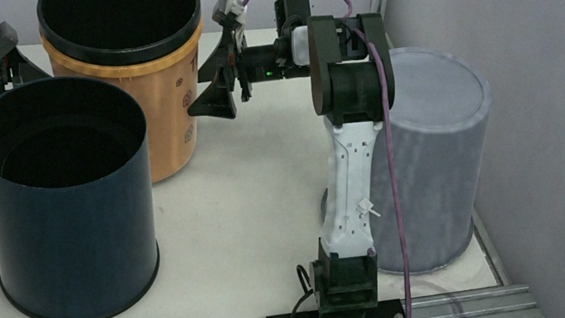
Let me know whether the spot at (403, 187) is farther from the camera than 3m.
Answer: No
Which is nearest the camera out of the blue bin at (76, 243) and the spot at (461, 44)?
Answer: The blue bin at (76, 243)
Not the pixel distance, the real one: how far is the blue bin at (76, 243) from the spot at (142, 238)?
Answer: Approx. 0.11m
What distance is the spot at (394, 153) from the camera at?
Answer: Approx. 1.25m
